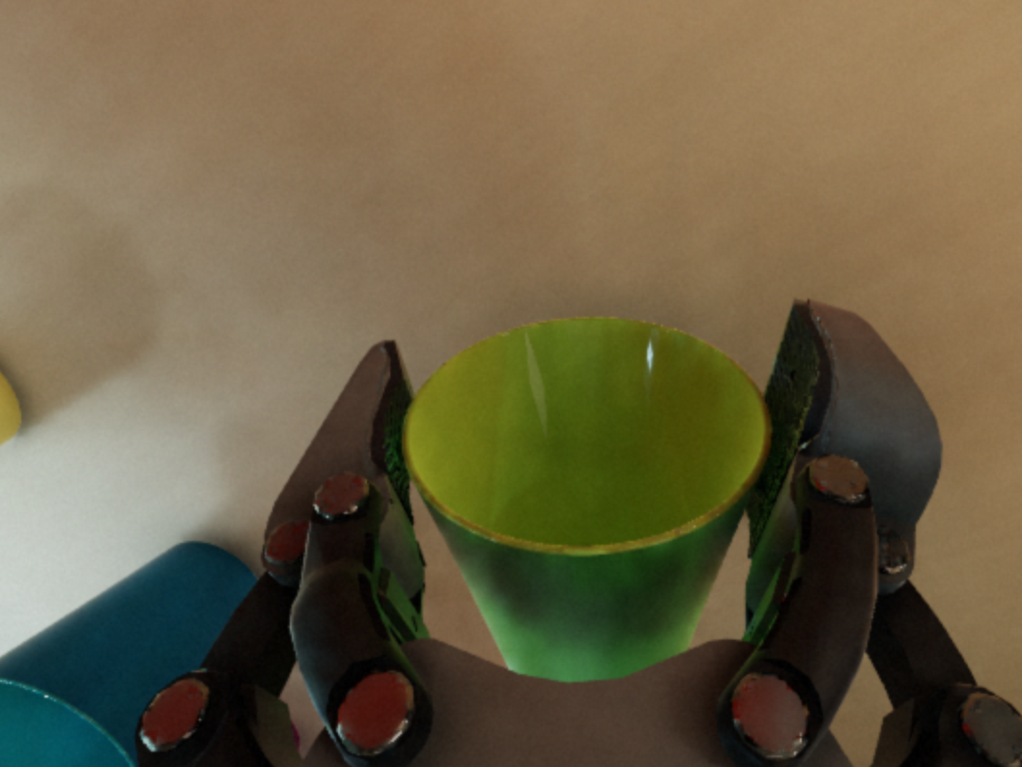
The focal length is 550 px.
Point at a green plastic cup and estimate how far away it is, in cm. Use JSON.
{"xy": [580, 493], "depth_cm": 17.0}
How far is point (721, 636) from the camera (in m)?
0.236
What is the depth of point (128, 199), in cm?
19.9
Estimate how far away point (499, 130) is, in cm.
17.0
